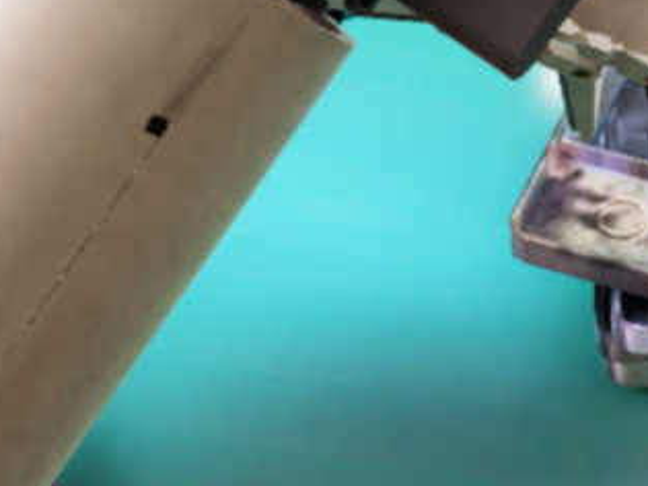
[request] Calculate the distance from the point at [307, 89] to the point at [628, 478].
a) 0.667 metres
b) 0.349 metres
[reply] b) 0.349 metres
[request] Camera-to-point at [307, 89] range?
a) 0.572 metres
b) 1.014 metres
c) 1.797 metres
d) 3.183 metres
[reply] a) 0.572 metres
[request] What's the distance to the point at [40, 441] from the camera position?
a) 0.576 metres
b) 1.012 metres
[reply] a) 0.576 metres
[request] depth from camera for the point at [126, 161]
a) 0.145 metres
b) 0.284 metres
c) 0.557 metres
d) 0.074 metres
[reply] c) 0.557 metres
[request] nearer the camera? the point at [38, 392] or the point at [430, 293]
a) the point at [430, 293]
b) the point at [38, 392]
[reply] b) the point at [38, 392]
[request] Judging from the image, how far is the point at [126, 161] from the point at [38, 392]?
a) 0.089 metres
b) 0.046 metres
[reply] b) 0.046 metres
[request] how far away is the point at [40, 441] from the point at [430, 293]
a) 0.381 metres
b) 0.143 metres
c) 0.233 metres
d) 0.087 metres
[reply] a) 0.381 metres
